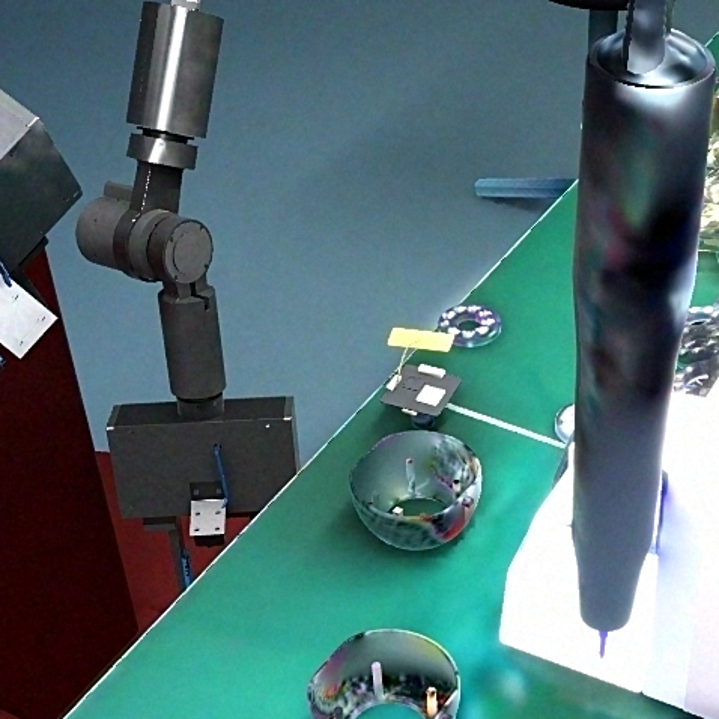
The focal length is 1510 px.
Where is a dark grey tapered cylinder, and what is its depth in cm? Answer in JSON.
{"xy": [655, 106], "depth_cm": 50.4}
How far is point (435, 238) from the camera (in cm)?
247.6
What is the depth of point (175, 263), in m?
1.13
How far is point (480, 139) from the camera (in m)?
2.71
